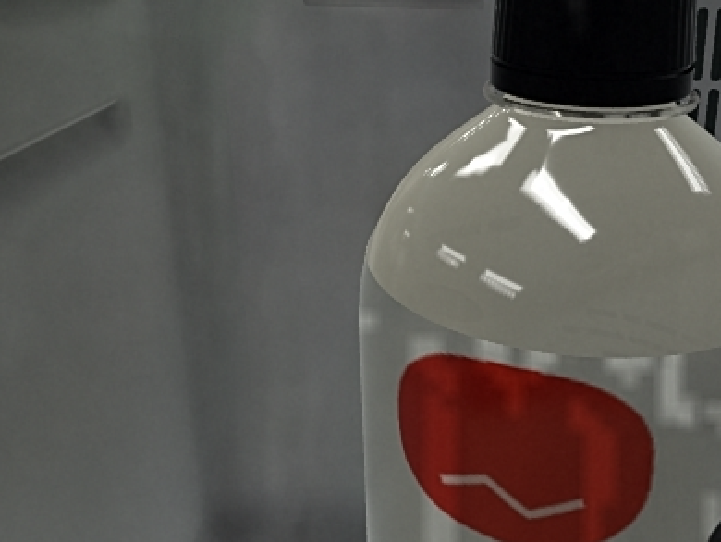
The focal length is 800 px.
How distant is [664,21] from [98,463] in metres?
0.197

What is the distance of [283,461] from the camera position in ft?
1.055

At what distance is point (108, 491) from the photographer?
0.247 metres

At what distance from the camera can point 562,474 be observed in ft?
0.345

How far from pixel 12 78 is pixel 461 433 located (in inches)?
5.23

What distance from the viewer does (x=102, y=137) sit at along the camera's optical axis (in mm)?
230

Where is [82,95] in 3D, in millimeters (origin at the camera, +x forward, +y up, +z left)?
(213, 46, 70)

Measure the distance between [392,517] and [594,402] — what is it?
4.4 centimetres

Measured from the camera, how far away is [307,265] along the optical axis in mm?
284

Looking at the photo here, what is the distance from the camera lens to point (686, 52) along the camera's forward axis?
0.344ft

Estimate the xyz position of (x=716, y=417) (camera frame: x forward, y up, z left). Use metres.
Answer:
(0.102, -0.019, -0.047)

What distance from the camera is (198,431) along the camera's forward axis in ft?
1.016

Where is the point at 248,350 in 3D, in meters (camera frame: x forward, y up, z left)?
(0.303, -0.027, 0.038)

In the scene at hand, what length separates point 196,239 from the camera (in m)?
0.283

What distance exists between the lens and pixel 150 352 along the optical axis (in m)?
0.266
